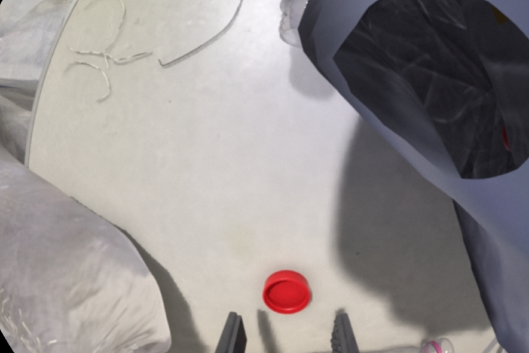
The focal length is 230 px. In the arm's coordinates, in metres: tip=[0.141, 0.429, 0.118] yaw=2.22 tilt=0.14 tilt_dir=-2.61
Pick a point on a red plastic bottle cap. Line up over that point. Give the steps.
Red plastic bottle cap: pixel (277, 295)
Going straight down, the gripper lands at: (288, 290)
Gap right in the image ~ -0.008 m
Gap up in the image ~ -0.004 m
Image right, in the arm's axes = (cos(yaw), sin(yaw)) = (cos(2.22), sin(2.22)) = (-0.605, 0.797)
Image up, in the arm's axes = (-sin(yaw), cos(yaw)) = (-0.797, -0.605)
Move = gap right * image right + gap up * image up = -0.008 * (-0.605, 0.797) + (-0.004) * (-0.797, -0.605) = (0.008, -0.004) m
Target = tip + move = (0.141, 0.429) + (0.008, -0.004) = (0.149, 0.425) m
Distance to move = sqrt(0.008**2 + (-0.004)**2) = 0.009 m
Lined up to begin with (within 0.02 m)? 0.009 < 0.02, so yes
